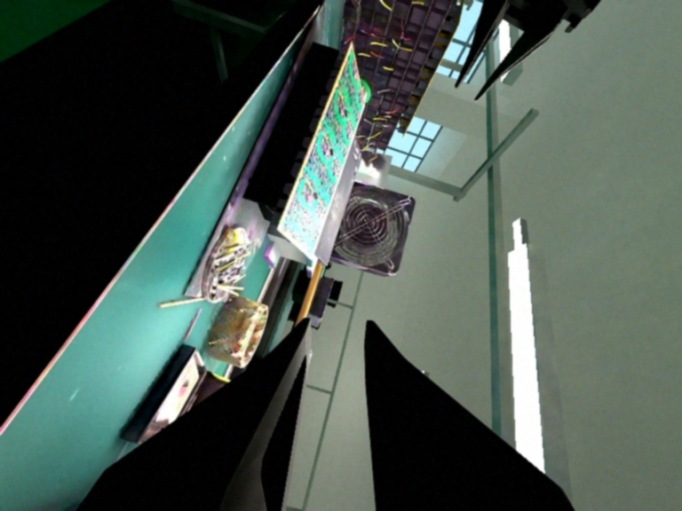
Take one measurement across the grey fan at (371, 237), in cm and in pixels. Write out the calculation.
Real size ≈ 18.8 cm
Endpoints: (361, 271), (386, 189)
Size in pixels = √((386 − 361)² + (271 − 189)²) = 86 px
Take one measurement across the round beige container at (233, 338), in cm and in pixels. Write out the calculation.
Real size ≈ 9.2 cm
Endpoints: (225, 362), (249, 299)
Size in pixels = √((249 − 225)² + (362 − 299)²) = 67 px
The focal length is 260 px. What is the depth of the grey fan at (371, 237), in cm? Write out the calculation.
Distance from the camera = focal length × real size ÷ size in pixels = 260 × 18.8 ÷ 86 = 56.8 cm
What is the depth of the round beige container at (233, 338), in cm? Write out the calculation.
Distance from the camera = focal length × real size ÷ size in pixels = 260 × 9.2 ÷ 67 = 35.7 cm
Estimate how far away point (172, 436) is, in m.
0.044
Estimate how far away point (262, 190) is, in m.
0.297
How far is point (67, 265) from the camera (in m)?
0.160
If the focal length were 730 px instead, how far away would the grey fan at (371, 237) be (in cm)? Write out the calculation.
Distance from the camera = focal length × real size ÷ size in pixels = 730 × 18.8 ÷ 86 = 159.6 cm
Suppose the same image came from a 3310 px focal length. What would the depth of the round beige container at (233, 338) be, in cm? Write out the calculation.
Distance from the camera = focal length × real size ÷ size in pixels = 3310 × 9.2 ÷ 67 = 454.5 cm
